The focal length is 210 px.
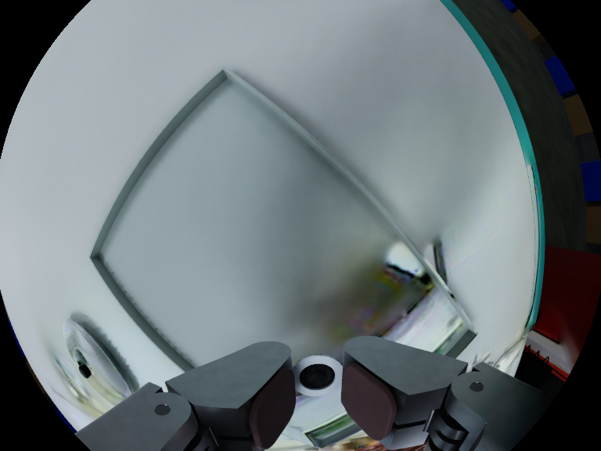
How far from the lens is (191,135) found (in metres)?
0.119

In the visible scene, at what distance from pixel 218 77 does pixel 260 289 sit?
0.141 metres

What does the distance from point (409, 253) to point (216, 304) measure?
13.0 cm

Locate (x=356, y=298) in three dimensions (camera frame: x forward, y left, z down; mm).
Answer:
(125, -35, 46)

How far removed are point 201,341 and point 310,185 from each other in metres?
0.134

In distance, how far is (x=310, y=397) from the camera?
0.428 ft

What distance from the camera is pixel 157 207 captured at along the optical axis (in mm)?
122

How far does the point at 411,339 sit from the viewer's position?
0.127 meters

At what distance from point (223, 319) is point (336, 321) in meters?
0.075

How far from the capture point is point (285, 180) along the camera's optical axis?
12.1cm

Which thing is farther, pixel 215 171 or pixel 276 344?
pixel 215 171

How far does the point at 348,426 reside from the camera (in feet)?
0.438

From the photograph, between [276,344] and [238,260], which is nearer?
[276,344]

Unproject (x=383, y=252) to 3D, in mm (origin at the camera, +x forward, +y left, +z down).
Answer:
(123, -51, 17)

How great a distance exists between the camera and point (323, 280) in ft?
0.408

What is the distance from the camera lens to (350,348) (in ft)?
0.256

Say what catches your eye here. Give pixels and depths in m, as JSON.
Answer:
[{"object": "shallow round dish", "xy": [107, 362], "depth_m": 0.131}]

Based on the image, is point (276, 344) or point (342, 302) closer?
point (276, 344)
